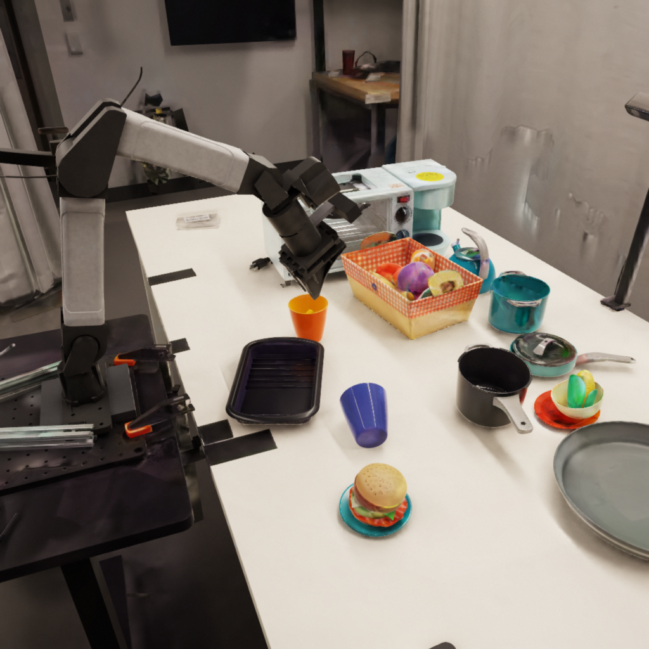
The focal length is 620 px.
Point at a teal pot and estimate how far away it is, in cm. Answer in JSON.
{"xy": [521, 291], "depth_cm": 128.5}
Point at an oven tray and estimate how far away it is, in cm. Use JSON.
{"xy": [293, 378], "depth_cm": 111.8}
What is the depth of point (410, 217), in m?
1.43
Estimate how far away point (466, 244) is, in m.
1.61
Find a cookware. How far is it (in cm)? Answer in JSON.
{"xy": [550, 348], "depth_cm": 113.1}
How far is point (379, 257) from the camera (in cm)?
138.7
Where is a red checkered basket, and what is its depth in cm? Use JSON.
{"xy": [446, 307], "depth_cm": 121.1}
